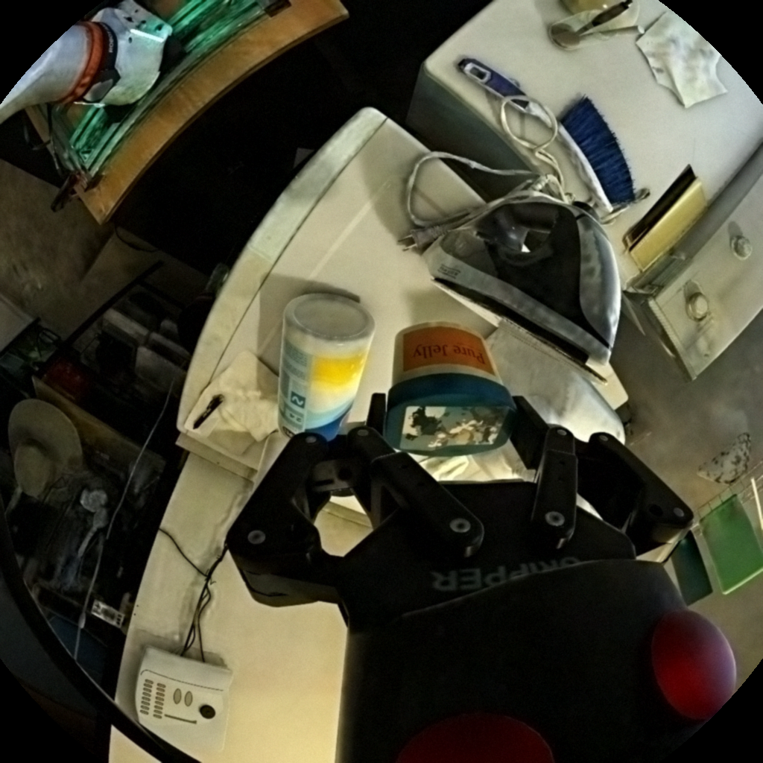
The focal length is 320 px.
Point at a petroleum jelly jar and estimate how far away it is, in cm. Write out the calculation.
Position in the image: (470, 349)
Edges: (393, 354), (490, 352)
Apparent size = sqrt((490 - 393)^2 + (354 - 352)^2) = 97 px
True size: about 5.6 cm
Depth = focal length * true size / apparent size = 320 * 5.6 / 97 = 18.5 cm
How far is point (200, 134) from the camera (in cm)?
88.5
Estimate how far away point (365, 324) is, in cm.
37.5
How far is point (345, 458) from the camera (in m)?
0.113
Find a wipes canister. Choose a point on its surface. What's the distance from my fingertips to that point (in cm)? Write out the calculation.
Where the fingertips would meet: pixel (446, 406), depth: about 16.9 cm
Wipes canister: pixel (338, 325), depth: about 35.9 cm
Forward = object depth - fingertip depth = 35.9 - 16.9 = 19.0 cm
Right of the fingertips: about -8.2 cm
Down from the fingertips: about -7.5 cm
Total distance = sqrt(forward^2 + right^2 + down^2) = sqrt(19.0^2 + (-8.2)^2 + (-7.5)^2) = 22.0 cm
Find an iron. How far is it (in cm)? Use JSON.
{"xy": [488, 270], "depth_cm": 22.9}
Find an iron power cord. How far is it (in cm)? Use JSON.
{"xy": [432, 223], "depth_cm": 33.5}
